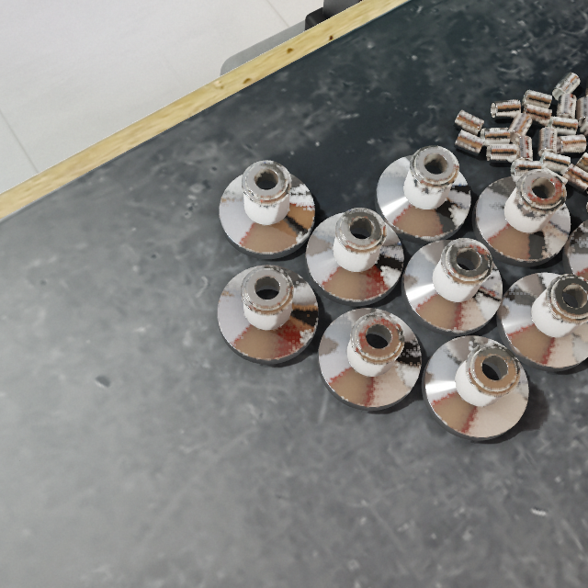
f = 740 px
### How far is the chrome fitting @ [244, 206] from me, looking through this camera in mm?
Its depth is about 420 mm.

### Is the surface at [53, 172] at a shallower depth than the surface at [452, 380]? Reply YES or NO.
NO

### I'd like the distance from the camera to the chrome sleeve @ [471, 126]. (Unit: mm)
Its depth is about 454 mm.

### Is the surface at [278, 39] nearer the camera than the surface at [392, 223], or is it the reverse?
The surface at [392, 223] is in front.

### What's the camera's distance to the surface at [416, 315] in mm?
412 mm from the camera.

